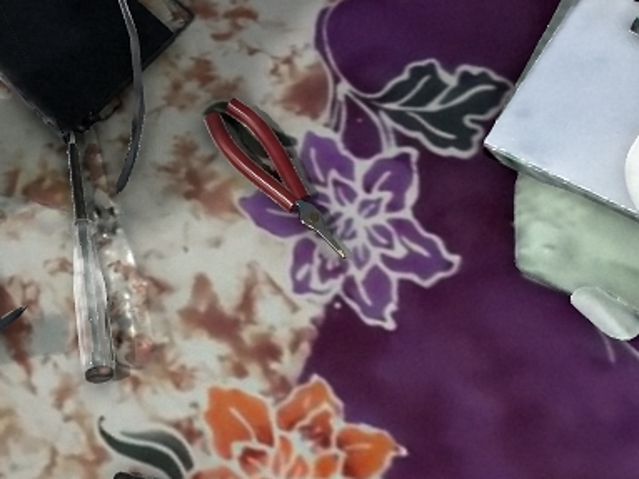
Let me know the depth of the clear screwdriver @ column 94, row 324. (Unit: millimeters)

Around 706 mm.

Calculate the distance from the red pliers @ column 299, row 196 to the clear screwdriver @ column 94, row 324. (Unit: millimeters)

Around 124 mm.

how far away is the red pliers @ column 299, row 196 from the camera in this shot
(Unit: millimeters)

Around 741 mm.

How far is the pale green cloth @ column 623, row 272 from where the picture was taken in millimeters?

Around 727 mm.

At what distance from the camera does the surface at column 102, row 55 appear in millimeters?

Around 772 mm.

In this picture, how far from the camera is the surface at column 222, row 453 in millimeters?

Around 699 mm.

Give me the depth of the surface at column 39, row 284. (Unit: millimeters)

Around 730 mm.

